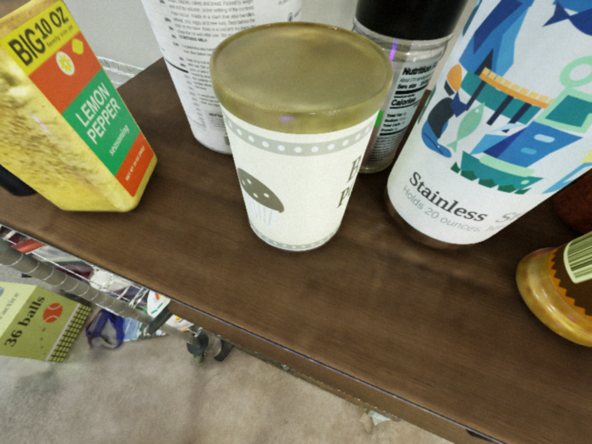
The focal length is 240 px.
extra camera distance the green cardboard box near 42,325 compared to the small can near 292,210: 79.7 centimetres
point 38,374 observed depth: 98.6 centimetres
real distance point 395,238 to point 422,187: 4.6 centimetres
point 531,342 distance to camera: 13.5 centimetres
point 395,238 distance to camera: 16.8 centimetres
